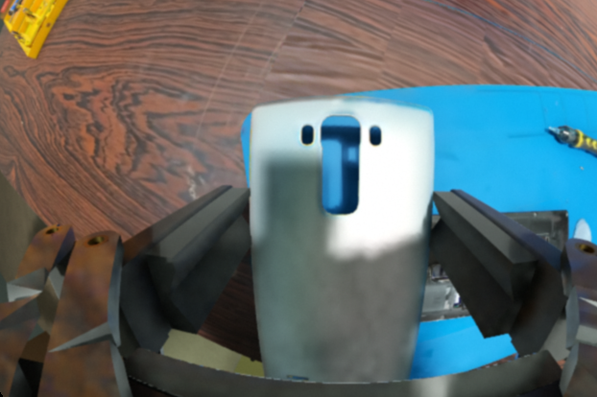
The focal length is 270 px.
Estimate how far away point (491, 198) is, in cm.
14.5
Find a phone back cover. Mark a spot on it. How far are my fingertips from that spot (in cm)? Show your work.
Where the fingertips would meet: pixel (341, 208), depth ≈ 10.8 cm
Phone back cover: pixel (311, 277), depth ≈ 9.7 cm
Forward = object depth - fingertip depth = 9.7 - 10.8 = -1.1 cm
Right of the fingertips ≈ -1.1 cm
Down from the fingertips ≈ 2.5 cm
Total distance = √(forward² + right² + down²) = √((-1.1)² + (-1.1)² + 2.5²) = 2.9 cm
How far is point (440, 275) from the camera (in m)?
0.141
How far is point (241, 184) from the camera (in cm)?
14.9
